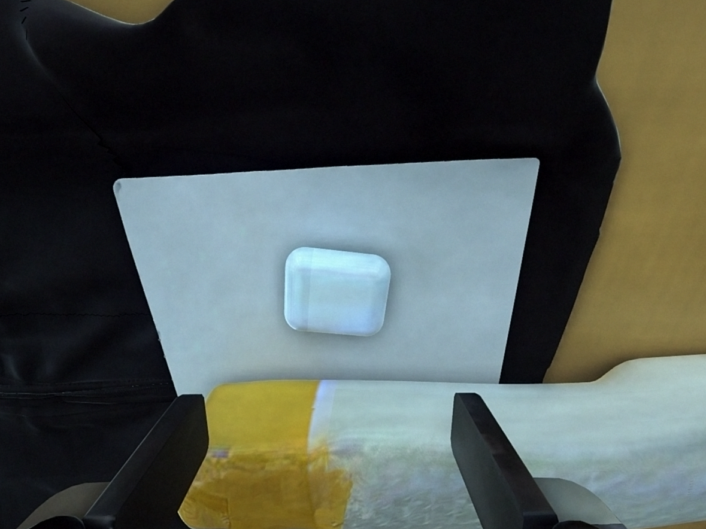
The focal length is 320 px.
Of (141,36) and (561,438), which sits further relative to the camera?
(561,438)

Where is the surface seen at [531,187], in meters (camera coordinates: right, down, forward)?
(0.085, -0.037, 0.153)

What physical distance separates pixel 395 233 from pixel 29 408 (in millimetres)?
259

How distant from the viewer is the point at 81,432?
0.686 ft

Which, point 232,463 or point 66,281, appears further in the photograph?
point 66,281

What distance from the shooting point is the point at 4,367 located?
0.191m

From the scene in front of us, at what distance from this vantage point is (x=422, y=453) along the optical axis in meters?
0.142

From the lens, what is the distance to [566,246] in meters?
0.179

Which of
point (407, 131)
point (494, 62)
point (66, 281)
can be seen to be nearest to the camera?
point (494, 62)

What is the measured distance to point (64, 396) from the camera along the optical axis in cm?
19.9

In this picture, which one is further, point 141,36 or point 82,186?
point 82,186

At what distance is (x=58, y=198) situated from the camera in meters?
0.150

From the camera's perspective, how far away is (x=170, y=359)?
0.607 ft

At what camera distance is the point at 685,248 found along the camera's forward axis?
0.190 meters

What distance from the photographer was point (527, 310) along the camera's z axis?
0.640 ft

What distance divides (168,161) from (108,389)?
0.504 feet

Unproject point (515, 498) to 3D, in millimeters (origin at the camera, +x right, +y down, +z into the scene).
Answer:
(31, 45, 61)

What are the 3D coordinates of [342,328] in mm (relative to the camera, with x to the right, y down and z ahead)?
(-5, 31, 155)

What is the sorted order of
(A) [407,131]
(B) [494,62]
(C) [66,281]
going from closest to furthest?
(B) [494,62]
(A) [407,131]
(C) [66,281]

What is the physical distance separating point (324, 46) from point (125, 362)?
211mm

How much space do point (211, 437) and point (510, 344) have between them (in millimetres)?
178

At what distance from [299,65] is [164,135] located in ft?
0.224
